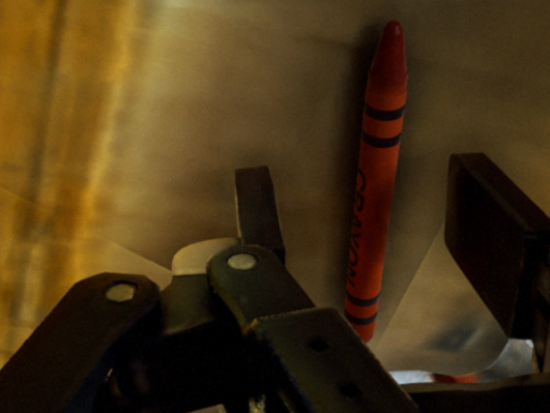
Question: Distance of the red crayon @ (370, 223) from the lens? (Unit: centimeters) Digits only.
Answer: 17.8

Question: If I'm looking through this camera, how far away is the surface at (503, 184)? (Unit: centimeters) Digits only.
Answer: 15.3

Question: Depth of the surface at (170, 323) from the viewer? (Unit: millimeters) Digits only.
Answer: 119

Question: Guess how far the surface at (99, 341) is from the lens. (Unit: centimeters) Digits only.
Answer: 10.6

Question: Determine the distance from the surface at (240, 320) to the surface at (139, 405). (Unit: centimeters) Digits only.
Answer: 2.3

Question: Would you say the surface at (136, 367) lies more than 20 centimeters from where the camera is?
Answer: no

